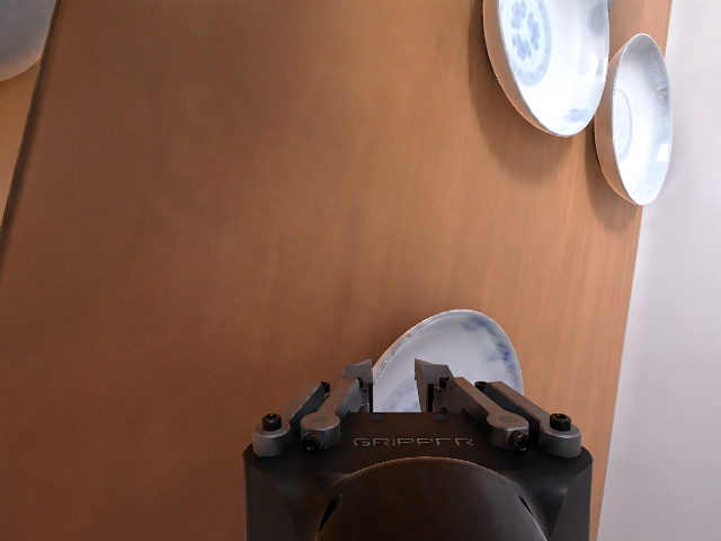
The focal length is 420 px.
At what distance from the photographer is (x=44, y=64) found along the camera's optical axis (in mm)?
184

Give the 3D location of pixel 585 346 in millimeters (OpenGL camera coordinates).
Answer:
(289, -98, -544)

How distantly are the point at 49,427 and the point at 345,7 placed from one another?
29.2 cm

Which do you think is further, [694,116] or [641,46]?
[694,116]

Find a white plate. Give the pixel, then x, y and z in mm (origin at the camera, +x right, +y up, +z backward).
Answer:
(628,159), at (362, 150, -572)

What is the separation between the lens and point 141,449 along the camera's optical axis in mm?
218

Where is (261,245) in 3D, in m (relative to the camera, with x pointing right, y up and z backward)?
(-0.059, 0.015, -0.253)

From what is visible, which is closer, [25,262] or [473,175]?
[25,262]

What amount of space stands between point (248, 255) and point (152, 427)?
0.342ft

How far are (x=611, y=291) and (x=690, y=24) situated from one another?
43.0 centimetres

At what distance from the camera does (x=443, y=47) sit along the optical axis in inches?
13.44

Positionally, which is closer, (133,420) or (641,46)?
(133,420)

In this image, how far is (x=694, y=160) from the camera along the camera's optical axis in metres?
0.60

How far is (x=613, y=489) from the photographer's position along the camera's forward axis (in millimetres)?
602

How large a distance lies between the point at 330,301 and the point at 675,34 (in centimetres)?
72.9

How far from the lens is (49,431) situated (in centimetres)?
19.3

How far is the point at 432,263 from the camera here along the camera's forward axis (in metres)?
0.35

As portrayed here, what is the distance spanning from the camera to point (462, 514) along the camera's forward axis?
0.07 meters
